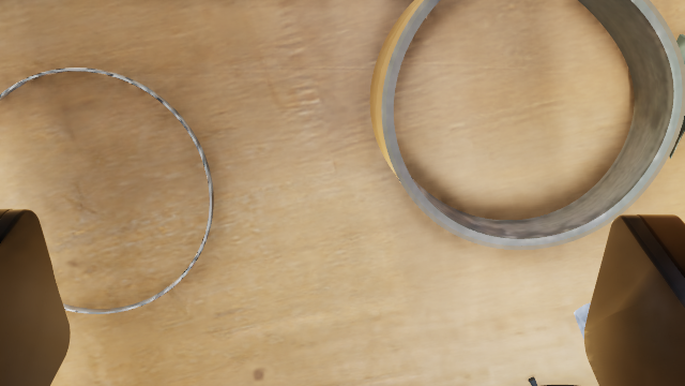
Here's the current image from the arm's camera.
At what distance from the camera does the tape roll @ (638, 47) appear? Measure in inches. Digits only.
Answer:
7.1
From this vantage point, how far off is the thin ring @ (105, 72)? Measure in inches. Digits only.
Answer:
7.6
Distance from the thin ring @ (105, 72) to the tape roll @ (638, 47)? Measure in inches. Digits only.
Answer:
6.1
